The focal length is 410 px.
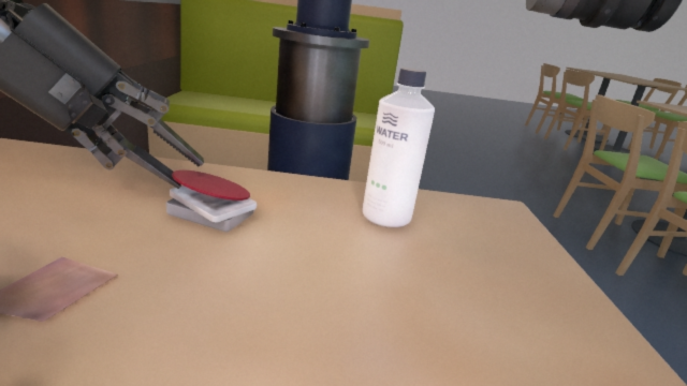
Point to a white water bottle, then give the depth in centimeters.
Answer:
[407, 152], 48.5 centimeters

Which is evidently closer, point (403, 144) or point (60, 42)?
point (60, 42)

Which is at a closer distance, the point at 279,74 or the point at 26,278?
the point at 26,278

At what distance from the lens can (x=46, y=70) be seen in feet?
1.272

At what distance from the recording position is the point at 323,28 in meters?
0.744

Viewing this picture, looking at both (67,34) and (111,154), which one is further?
(111,154)

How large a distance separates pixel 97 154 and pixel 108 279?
0.145 metres

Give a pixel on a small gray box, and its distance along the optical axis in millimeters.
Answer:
(188, 213), 477 millimeters

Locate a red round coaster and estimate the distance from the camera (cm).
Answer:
(235, 193), 48.9 cm

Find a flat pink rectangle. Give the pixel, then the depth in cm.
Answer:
[68,284], 35.6 cm

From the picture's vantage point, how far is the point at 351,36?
0.766m

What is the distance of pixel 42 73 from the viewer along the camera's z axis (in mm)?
388

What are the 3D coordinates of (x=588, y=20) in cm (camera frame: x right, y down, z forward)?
(28.3, -19.9, 47.7)

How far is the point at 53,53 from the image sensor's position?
38.4 cm

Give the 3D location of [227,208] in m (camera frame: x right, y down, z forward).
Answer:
(-0.132, 0.018, 0.470)

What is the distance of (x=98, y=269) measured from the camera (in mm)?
379

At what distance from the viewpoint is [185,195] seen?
487 millimetres

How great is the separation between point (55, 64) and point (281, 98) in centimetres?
44.2

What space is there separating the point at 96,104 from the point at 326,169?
1.573ft

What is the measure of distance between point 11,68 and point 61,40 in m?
0.051

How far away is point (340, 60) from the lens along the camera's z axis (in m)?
0.753
